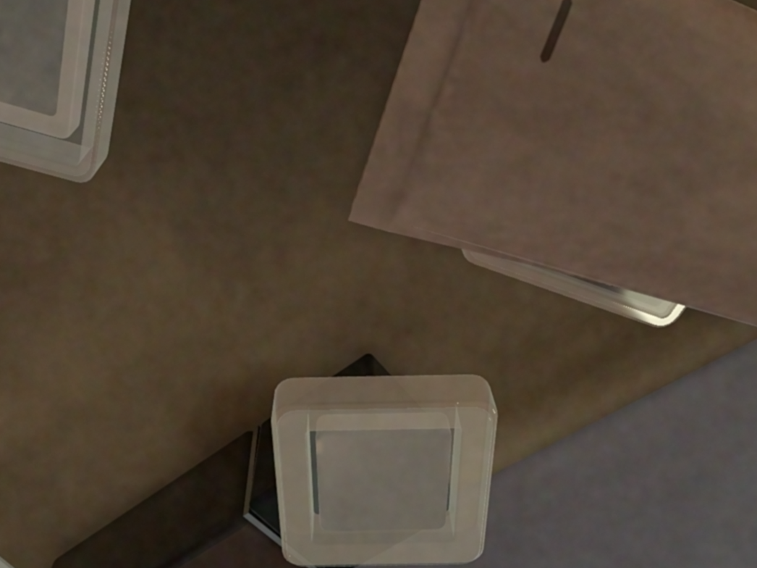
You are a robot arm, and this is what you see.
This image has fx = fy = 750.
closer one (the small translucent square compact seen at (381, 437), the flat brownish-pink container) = the flat brownish-pink container
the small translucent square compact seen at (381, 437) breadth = 4 cm
